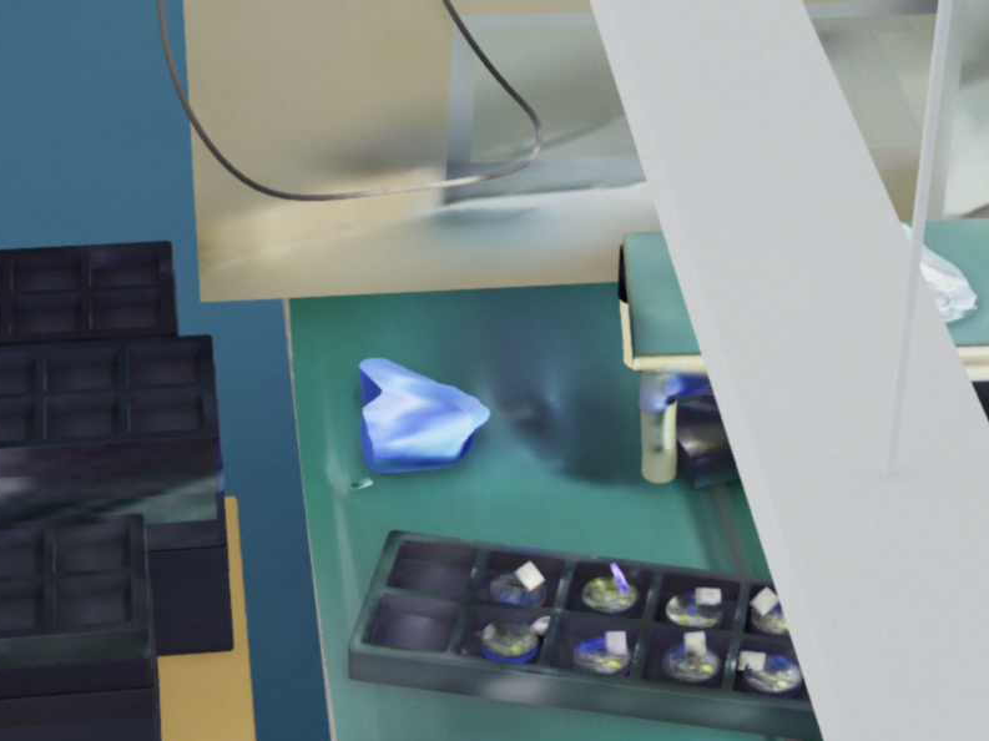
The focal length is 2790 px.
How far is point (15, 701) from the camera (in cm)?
211.3
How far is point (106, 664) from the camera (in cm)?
210.8
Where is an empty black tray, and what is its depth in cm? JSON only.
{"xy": [39, 608], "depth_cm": 213.7}
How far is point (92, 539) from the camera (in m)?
2.201
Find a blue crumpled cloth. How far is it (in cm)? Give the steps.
Pixel: (437, 414)
Endpoints: (361, 415), (488, 415)
Span in pixels = 488 - 361 = 127 px
True span ≈ 10.3 cm
Depth = focal length × true span / span in pixels = 2790 × 10.3 / 127 = 226.3 cm
